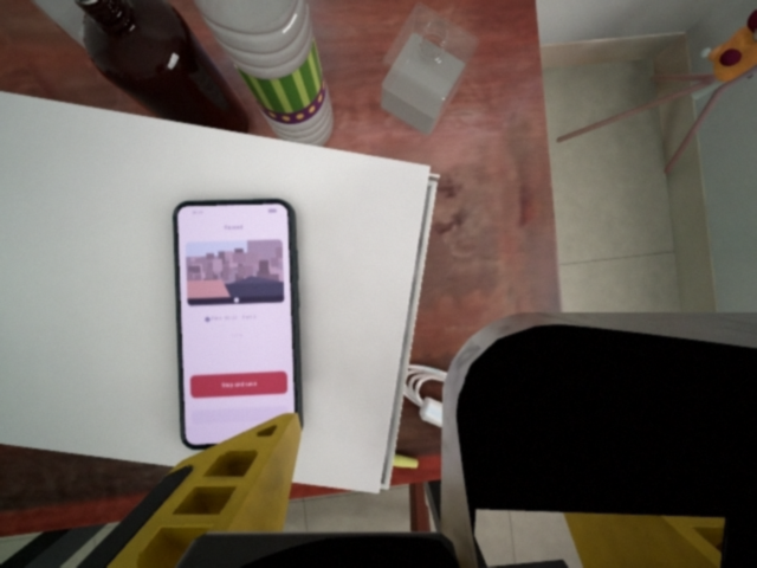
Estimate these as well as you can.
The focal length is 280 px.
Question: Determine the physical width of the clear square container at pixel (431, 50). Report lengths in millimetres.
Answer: 81 millimeters

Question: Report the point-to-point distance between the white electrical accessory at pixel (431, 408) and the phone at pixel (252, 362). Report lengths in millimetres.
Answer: 197 millimeters

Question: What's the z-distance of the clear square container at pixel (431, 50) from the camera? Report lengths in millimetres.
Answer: 240 millimeters

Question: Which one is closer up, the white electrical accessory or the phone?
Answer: the phone

